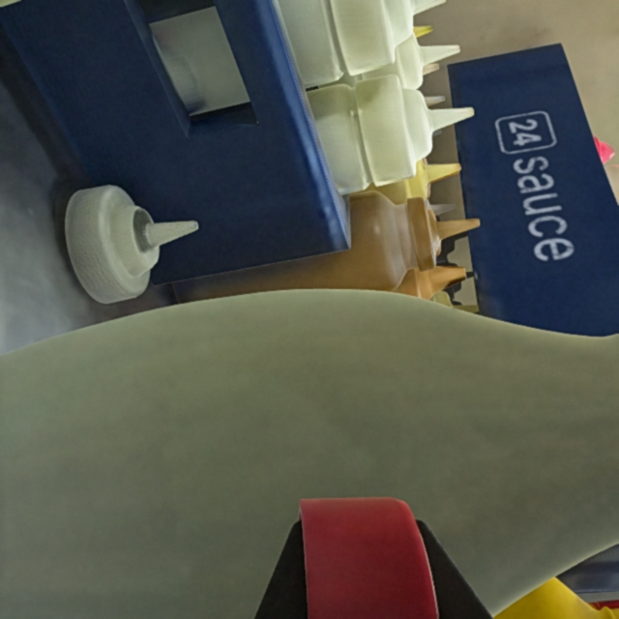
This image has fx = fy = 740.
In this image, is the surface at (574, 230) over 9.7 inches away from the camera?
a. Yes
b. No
a
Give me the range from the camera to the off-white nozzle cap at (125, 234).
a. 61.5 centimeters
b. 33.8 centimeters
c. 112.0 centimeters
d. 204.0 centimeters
b
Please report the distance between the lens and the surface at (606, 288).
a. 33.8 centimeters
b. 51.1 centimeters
b
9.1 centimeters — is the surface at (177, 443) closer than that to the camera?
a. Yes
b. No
b
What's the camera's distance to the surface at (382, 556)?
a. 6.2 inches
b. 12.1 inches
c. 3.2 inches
c
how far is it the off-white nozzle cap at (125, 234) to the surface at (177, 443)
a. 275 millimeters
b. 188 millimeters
b
